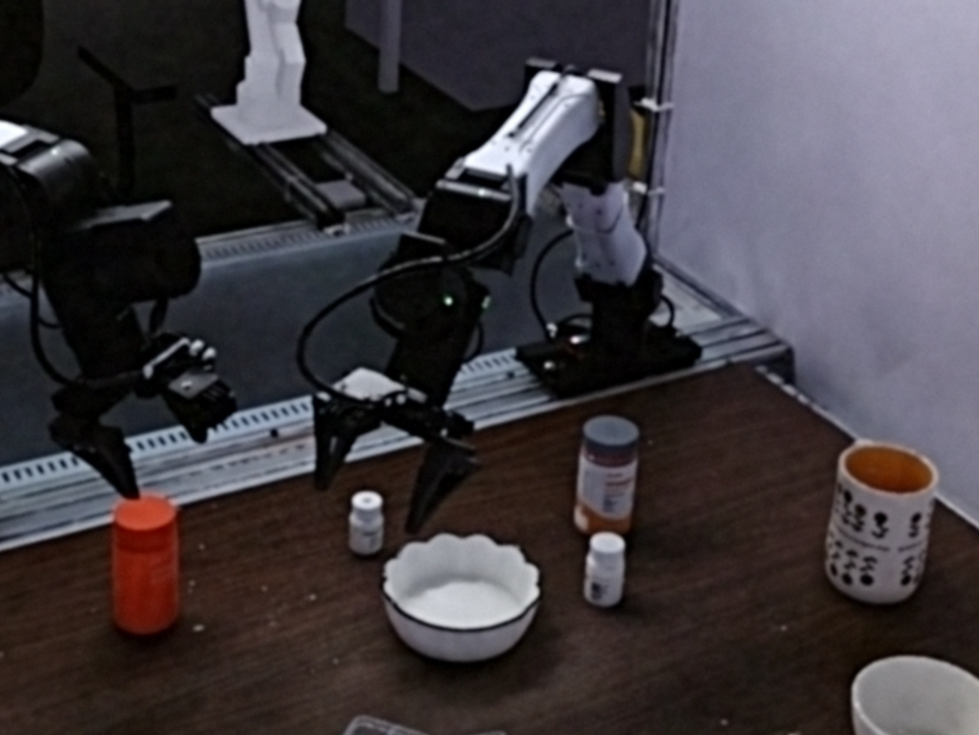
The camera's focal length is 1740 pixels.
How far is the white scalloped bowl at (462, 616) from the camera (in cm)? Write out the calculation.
Actual size: about 13.2 cm
Opposite edges: (384, 596), (540, 596)
Apparent size = 540 - 384 = 156 px
Depth = focal length * actual size / apparent size = 1740 * 13.2 / 156 = 147.2 cm
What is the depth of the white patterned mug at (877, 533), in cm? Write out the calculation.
Actual size: about 14.3 cm
Opposite edges: (865, 602), (893, 445)
Apparent size = sqrt((893 - 865)^2 + (602 - 445)^2) = 159 px
Depth = focal length * actual size / apparent size = 1740 * 14.3 / 159 = 156.5 cm
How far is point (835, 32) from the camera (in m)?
1.894
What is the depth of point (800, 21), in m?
1.941
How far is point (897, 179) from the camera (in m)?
1.845
